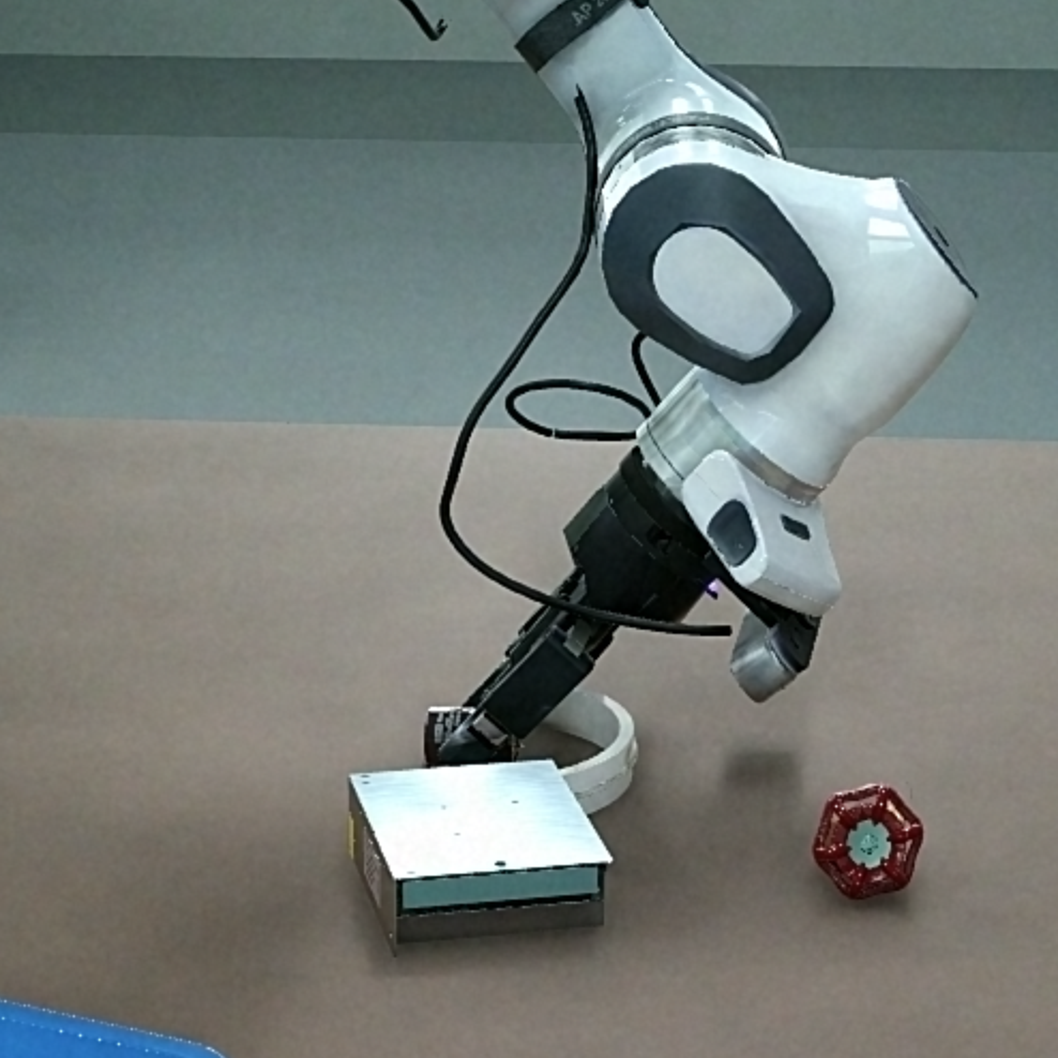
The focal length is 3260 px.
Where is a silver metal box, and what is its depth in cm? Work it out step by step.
Pixel: (519, 870)
Edges: (357, 867), (597, 833)
Size in pixels = sqrt((597 - 357)^2 + (867 - 833)^2) = 242 px
Physical size ≈ 11.8 cm
Depth = focal length * physical size / size in pixels = 3260 * 11.8 / 242 = 159.0 cm
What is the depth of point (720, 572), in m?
1.585
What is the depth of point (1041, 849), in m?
1.571
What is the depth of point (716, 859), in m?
1.558
